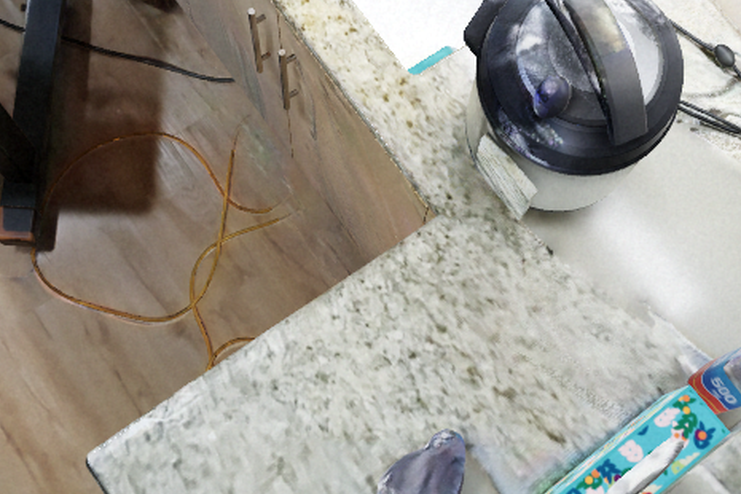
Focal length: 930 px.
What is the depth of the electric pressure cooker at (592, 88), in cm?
111.3
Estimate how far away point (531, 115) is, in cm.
108.1
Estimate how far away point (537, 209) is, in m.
1.270
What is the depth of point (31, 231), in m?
2.007
